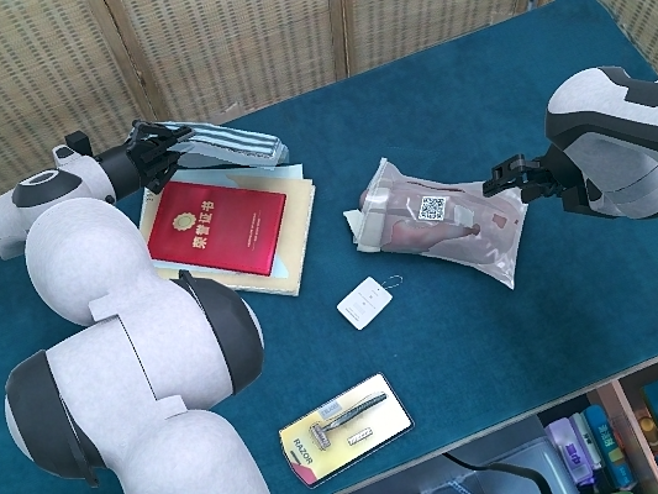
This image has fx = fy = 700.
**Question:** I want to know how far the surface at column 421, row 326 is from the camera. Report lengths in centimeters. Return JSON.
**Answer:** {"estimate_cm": 113.7}

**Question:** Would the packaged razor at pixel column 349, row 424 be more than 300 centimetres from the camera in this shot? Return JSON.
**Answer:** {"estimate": false}

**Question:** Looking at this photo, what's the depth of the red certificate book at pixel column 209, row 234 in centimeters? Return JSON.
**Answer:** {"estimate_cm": 121.1}

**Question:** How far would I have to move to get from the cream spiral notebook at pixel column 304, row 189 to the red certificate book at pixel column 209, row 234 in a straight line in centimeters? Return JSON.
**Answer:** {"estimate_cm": 18.5}

